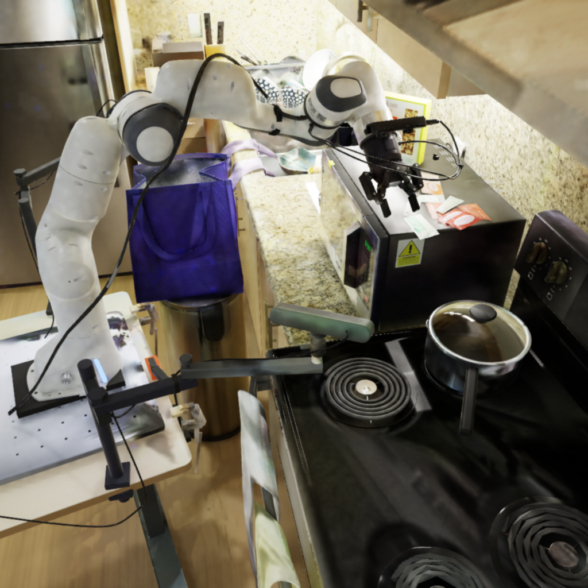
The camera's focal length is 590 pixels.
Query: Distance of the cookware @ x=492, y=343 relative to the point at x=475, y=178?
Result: 0.51 metres
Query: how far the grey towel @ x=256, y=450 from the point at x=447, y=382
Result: 0.41 metres
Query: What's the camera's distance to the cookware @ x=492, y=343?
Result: 1.15 metres
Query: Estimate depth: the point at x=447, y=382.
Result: 1.20 metres
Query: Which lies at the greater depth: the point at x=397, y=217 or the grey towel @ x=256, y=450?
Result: The point at x=397, y=217
